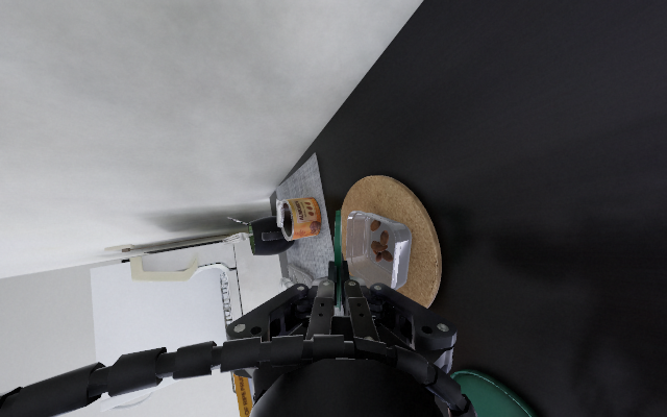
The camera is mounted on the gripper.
Question: What's the sideways correction so the jaws line up with the opened can @ (299, 212), in cm? Number only. Count right as positive.
Answer: -6.9

Question: What vertical jog, in the tool frame, puts the fingertips in line with the opened can @ (299, 212), in cm? Number only. Count up as positive.
Answer: 0.5

Question: If we only count the gripper's forward direction, how far is the opened can @ (299, 212) from the fingertips, in cm? Number only.
Answer: 21.6

